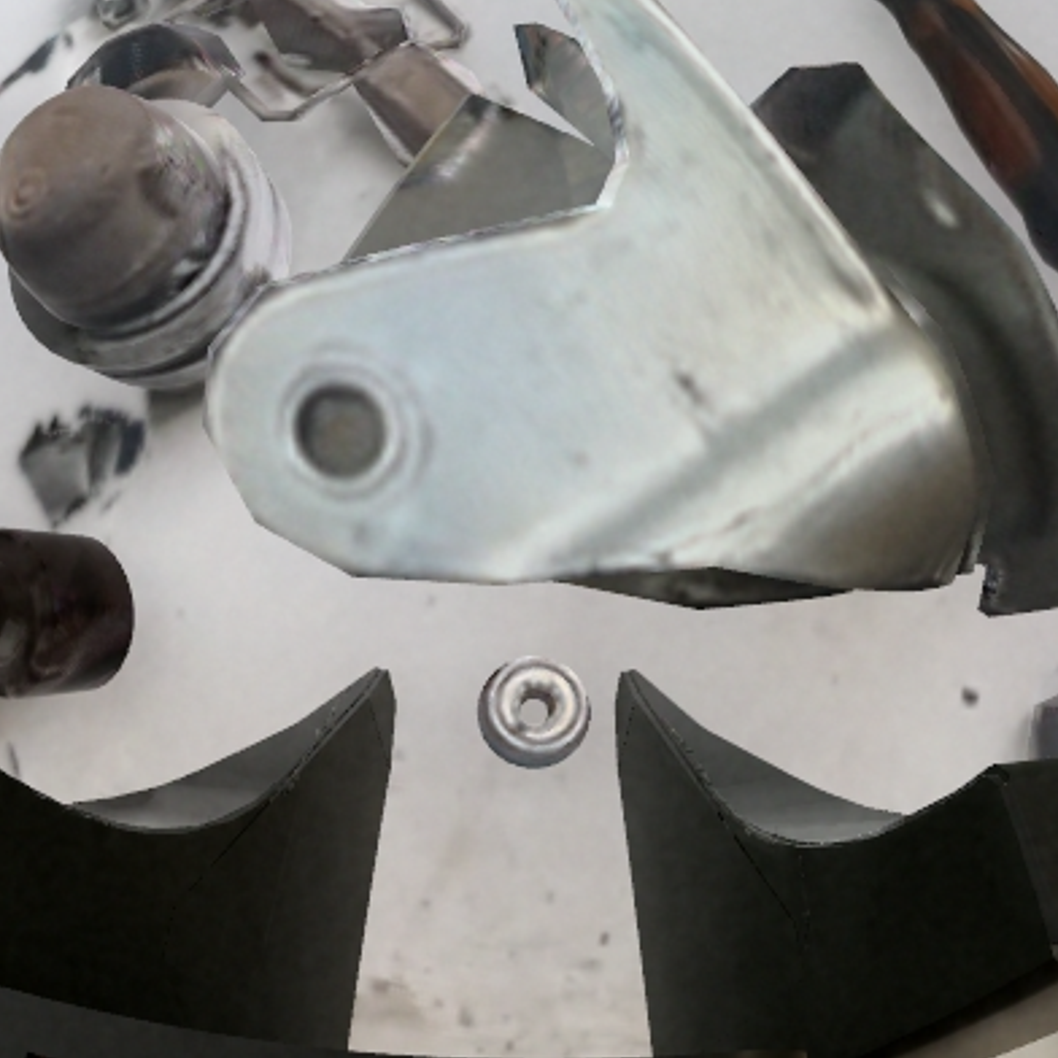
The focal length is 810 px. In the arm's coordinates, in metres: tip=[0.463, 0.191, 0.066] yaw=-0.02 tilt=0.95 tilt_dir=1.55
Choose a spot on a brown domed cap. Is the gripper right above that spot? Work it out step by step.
Brown domed cap: at (130, 160)
Going straight down, the gripper lands at: (505, 663)
Gap right in the picture ≈ -0.063 m
Gap up in the picture ≈ 0.078 m
Picture right, in the arm's axes = (cos(yaw), sin(yaw)) = (cos(-0.02), sin(-0.02)) = (1.000, -0.020)
Picture up, in the arm's axes = (-sin(yaw), cos(yaw)) = (0.020, 1.000)
Move = gap right × picture right + gap up × picture up = -0.063 × (1.000, -0.020) + 0.078 × (0.020, 1.000) = (-0.061, 0.079) m
New position = tip + move = (0.463, 0.191) + (-0.061, 0.079) = (0.402, 0.270) m
Distance to move = √((-0.061)² + 0.079²) = 0.100 m
Lined up (within 0.02 m)? 0.100 ≥ 0.02, so no
